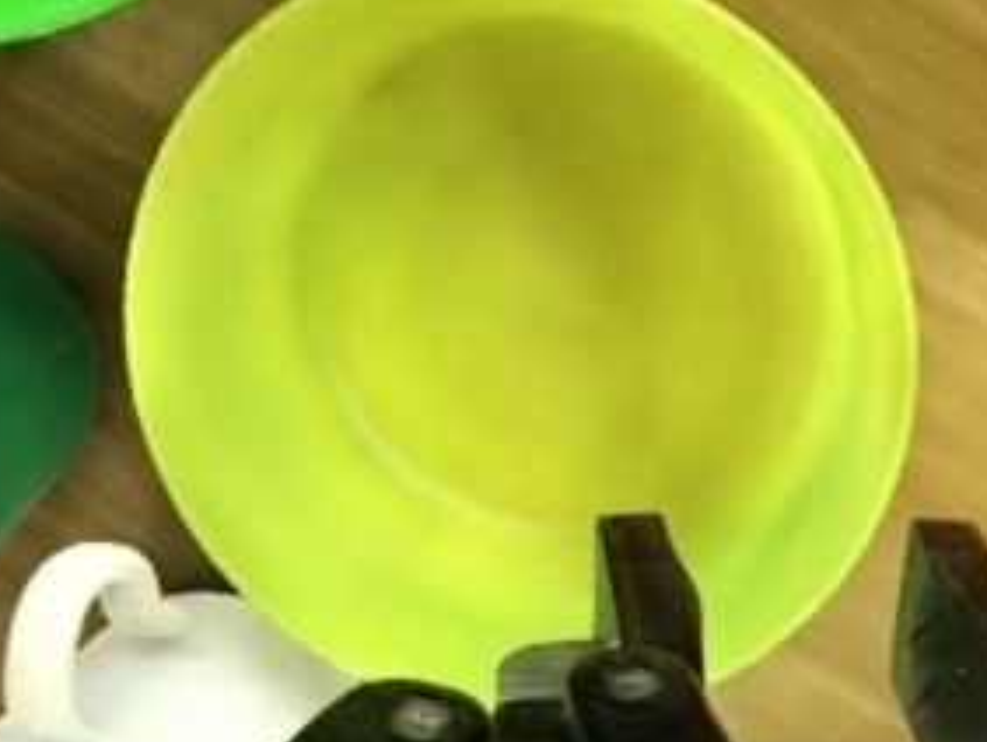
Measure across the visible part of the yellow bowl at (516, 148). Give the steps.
True size ≈ 12.0 cm
Edges: (130, 370), (906, 271)
Size in the image = √((906 − 130)² + (370 − 271)²) = 782 px
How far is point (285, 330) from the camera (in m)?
0.267
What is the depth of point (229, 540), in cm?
24.7
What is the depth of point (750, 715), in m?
0.294
